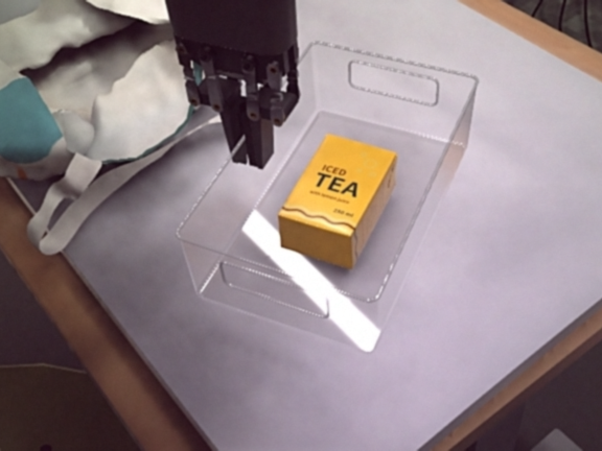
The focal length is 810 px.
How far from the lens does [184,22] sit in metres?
0.57

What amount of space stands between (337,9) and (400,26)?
0.08m

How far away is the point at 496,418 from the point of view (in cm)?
58.9

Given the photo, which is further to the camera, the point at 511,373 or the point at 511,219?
the point at 511,219

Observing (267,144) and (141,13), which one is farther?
(141,13)

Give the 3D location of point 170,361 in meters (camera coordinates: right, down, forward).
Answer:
(-0.096, 0.101, 0.605)

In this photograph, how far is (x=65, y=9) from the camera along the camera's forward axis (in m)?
0.86

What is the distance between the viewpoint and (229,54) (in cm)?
58.7

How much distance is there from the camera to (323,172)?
66.0 centimetres

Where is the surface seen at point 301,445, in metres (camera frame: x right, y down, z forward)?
(0.000, 0.149, 0.551)

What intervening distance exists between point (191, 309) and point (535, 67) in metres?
0.44

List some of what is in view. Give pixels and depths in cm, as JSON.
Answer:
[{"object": "yellow drink carton", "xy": [320, 212], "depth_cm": 62.9}, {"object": "white tote bag", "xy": [118, 109], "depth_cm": 76.0}]

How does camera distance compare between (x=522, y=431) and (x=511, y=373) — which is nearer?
(x=511, y=373)

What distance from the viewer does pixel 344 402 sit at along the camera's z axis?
1.873 ft

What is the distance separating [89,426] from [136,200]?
0.32 meters

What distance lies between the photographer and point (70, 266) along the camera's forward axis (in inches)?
27.80

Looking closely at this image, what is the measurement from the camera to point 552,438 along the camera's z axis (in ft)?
3.95

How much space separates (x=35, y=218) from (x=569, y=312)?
0.42 metres
